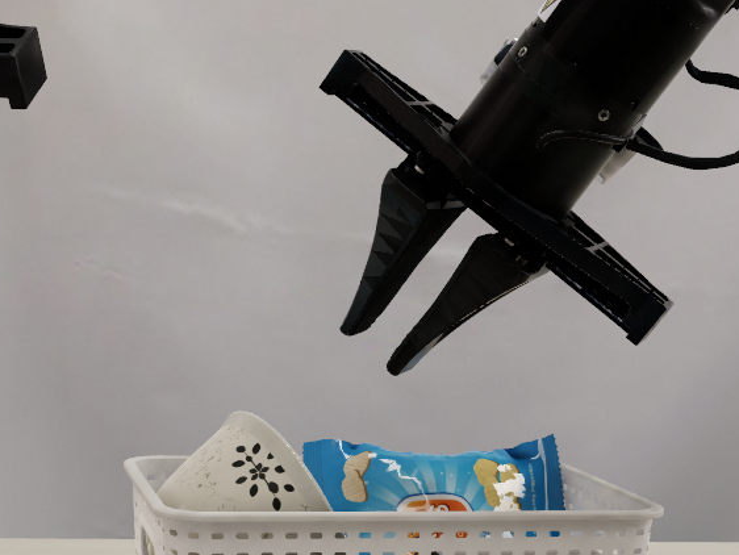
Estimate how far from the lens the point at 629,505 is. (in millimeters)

726

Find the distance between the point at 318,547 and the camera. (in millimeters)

653

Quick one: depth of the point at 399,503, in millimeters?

769

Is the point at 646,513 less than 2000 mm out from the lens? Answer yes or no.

Yes.

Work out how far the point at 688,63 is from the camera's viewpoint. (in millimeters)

642

